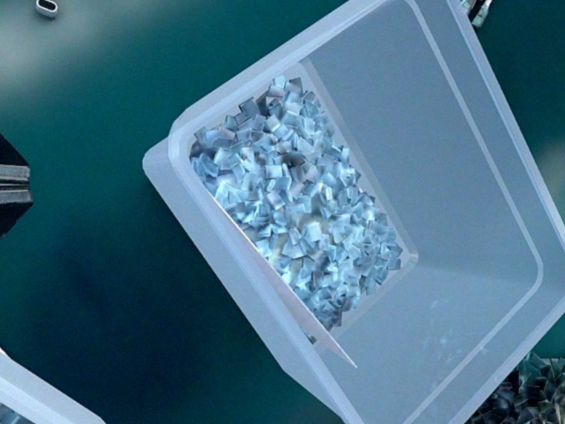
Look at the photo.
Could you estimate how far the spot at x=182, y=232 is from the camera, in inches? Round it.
around 13 inches
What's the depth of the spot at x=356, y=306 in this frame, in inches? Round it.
around 15 inches
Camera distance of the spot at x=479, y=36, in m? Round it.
around 0.43 metres
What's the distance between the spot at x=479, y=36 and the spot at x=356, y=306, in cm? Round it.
around 24 centimetres
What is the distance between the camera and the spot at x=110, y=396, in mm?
around 310 millimetres
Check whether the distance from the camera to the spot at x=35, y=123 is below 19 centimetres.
no
